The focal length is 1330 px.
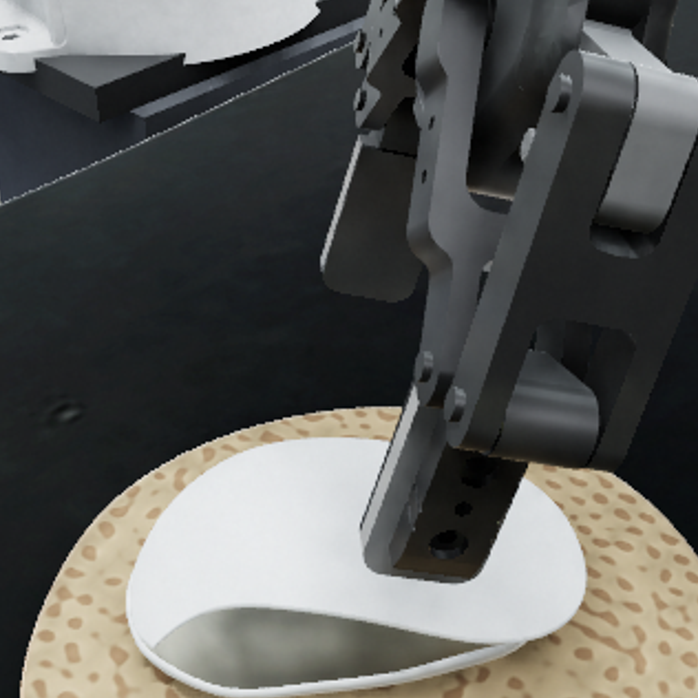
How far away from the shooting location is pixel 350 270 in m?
0.31

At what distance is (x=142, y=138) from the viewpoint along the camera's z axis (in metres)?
0.55

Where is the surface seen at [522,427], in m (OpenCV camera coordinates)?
(0.024, 0.011, 0.188)

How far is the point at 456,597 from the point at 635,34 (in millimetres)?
131

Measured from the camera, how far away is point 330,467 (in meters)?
0.29

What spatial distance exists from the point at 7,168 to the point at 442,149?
49.4 centimetres

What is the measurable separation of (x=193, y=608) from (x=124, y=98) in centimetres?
31.6

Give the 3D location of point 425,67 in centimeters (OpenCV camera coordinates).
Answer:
(1.2, -4.6, 21.4)

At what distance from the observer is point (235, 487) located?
11.54 inches

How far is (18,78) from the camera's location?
57.9 cm

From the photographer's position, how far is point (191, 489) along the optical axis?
308 mm

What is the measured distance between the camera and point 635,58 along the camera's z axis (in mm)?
181

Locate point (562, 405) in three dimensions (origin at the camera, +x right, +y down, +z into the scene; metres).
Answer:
(0.030, 0.008, 0.190)

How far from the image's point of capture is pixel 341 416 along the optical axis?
0.36m

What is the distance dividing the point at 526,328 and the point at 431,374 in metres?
0.03

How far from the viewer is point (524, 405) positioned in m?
0.19

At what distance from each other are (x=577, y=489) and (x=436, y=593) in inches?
2.82
